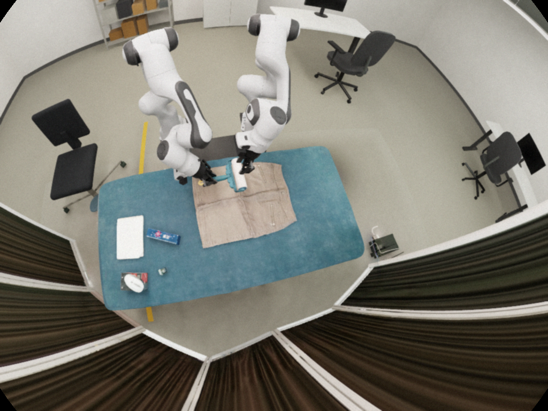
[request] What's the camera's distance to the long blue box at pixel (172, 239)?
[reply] 38.9 in
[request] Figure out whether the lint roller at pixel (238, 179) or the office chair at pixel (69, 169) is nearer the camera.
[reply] the lint roller
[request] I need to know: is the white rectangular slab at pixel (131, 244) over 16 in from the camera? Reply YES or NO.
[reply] YES
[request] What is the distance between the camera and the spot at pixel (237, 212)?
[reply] 44.4 in
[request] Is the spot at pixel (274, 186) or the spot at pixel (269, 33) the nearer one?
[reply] the spot at pixel (269, 33)
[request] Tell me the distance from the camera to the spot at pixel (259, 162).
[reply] 49.5 in
